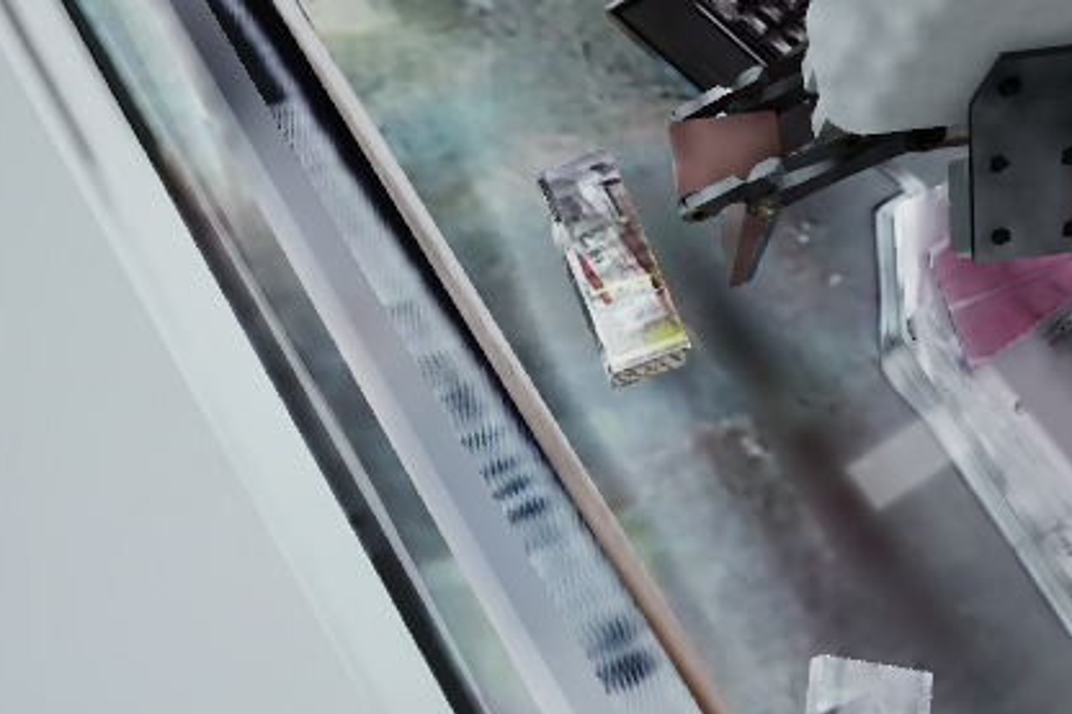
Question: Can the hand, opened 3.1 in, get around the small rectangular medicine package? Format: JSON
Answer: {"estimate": true}

